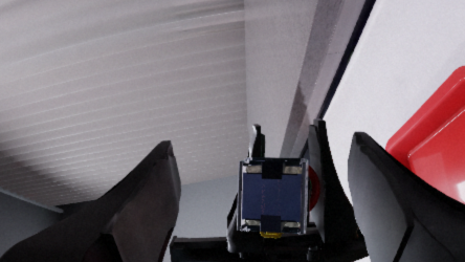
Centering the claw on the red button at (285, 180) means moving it 0.4 in right and 0.8 in down.
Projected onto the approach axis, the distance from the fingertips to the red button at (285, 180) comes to 0.4 in.
